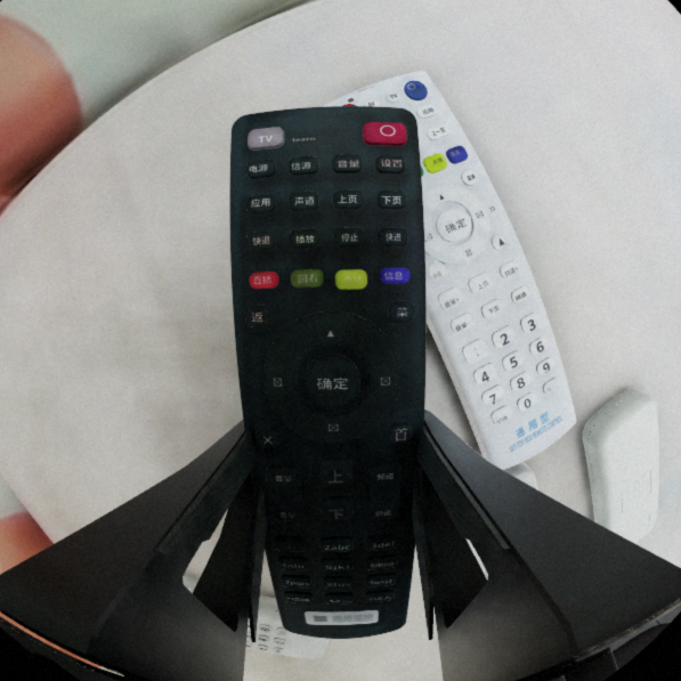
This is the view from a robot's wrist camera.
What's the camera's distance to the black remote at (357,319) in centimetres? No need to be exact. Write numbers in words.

eight centimetres

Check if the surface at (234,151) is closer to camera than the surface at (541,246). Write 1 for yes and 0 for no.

1

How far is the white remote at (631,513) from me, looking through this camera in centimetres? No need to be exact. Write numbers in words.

fifteen centimetres

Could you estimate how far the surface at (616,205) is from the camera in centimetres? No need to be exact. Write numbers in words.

fourteen centimetres

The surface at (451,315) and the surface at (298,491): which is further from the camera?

the surface at (451,315)

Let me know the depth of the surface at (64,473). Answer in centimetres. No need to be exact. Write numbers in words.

seventeen centimetres

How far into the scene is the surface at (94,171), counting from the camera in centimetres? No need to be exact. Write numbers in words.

fourteen centimetres

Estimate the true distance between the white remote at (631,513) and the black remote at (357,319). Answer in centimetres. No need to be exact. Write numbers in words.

twenty-three centimetres

